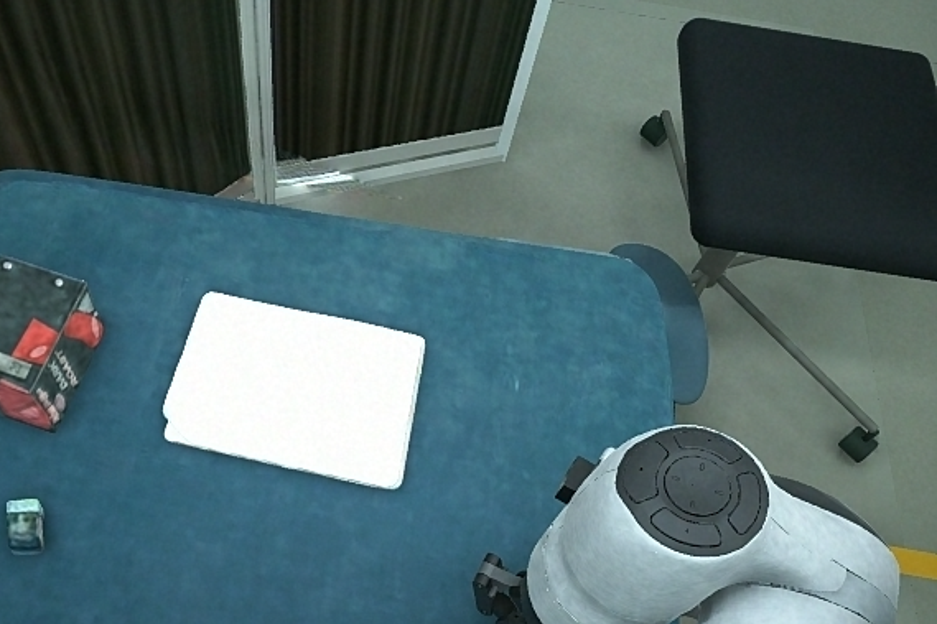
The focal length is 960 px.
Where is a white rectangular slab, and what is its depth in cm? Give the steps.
Location: (239, 402)
Edges: (179, 363), (413, 414)
Size in the image = sqrt((413 - 179)^2 + (414 - 363)^2) = 239 px
Real size ≈ 22.0 cm
Depth = focal length * real size / size in the image = 960 * 22.0 / 239 = 88.4 cm
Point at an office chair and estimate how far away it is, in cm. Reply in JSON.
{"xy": [758, 130], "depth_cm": 142.6}
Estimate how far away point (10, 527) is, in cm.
77.3
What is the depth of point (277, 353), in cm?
89.7
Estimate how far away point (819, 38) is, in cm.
154.9
